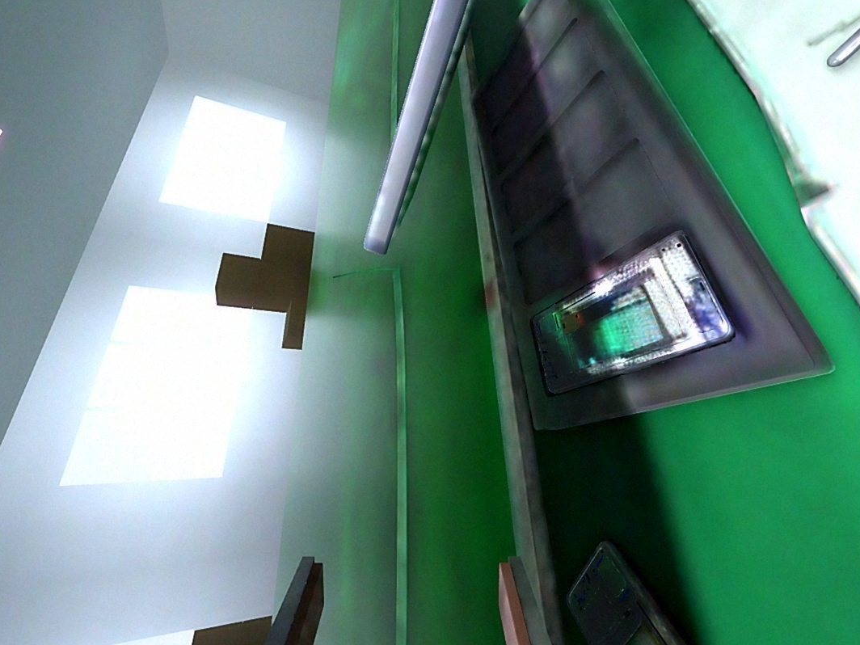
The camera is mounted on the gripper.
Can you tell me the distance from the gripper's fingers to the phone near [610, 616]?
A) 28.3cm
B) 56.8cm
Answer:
A
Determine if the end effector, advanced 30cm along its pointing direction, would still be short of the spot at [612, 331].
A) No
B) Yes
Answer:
A
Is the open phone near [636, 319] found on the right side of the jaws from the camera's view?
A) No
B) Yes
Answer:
B
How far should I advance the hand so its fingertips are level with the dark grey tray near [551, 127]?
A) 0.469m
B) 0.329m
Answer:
B
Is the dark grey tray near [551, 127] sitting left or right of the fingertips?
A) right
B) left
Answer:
A
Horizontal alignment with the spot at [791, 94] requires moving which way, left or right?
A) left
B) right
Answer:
B
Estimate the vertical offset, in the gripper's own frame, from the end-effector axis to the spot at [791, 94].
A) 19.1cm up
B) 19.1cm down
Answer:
A
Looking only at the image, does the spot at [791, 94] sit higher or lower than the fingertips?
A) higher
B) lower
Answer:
A
